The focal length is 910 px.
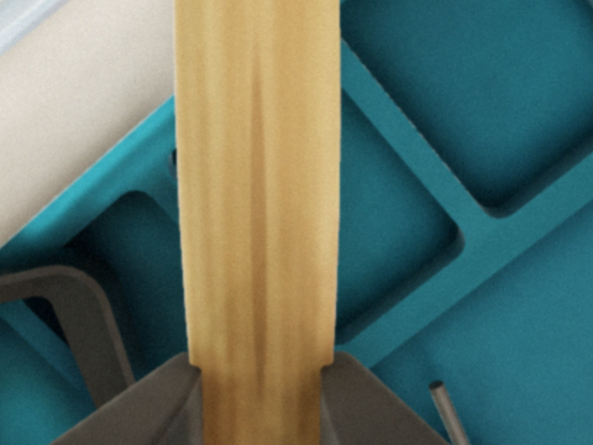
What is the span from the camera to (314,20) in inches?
2.67

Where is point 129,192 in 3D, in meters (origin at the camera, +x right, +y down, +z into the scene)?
(-0.024, -0.004, 0.133)

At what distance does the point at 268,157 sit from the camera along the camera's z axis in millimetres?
71

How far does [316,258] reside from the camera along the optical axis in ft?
0.241

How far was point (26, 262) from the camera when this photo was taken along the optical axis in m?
0.130

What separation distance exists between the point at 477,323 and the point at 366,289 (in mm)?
18

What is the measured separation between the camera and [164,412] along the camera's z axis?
6.2 centimetres

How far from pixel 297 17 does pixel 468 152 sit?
68 millimetres

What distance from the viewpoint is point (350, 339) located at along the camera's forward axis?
134 mm

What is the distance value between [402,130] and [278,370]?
0.057m

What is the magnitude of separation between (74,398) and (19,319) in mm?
18

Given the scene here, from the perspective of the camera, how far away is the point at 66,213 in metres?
0.128

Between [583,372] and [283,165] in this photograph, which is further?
[583,372]

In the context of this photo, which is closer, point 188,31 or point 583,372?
point 188,31

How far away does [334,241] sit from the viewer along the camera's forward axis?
0.074 m

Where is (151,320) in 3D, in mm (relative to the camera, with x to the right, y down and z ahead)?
(-22, 15, 139)

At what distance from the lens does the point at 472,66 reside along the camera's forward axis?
127 mm

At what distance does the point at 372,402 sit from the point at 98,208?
2.86 inches

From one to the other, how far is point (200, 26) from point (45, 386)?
9.0 cm

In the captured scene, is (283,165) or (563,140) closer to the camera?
(283,165)

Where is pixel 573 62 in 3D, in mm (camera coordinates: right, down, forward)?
(39, -22, 127)
